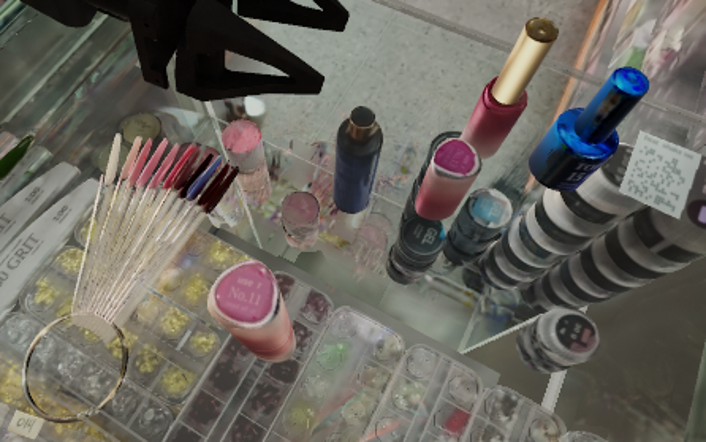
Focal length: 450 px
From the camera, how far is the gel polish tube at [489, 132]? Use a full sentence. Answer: The distance between the lens and the gel polish tube at [489, 132] is 268 mm.
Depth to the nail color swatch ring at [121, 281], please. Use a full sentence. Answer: The nail color swatch ring at [121, 281] sits 239 mm from the camera.
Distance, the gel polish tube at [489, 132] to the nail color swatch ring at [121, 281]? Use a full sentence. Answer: The vector from the gel polish tube at [489, 132] to the nail color swatch ring at [121, 281] has a length of 225 mm.
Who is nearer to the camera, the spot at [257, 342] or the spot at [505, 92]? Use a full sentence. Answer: Comparing the spot at [257, 342] and the spot at [505, 92], the smaller distance from the camera belongs to the spot at [257, 342].
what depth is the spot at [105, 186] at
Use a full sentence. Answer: The distance between the lens and the spot at [105, 186] is 265 mm.
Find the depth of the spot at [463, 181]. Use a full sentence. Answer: The distance from the camera to the spot at [463, 181] is 233 mm.
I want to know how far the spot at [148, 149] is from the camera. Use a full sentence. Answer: The camera is separated from the spot at [148, 149] by 273 mm.
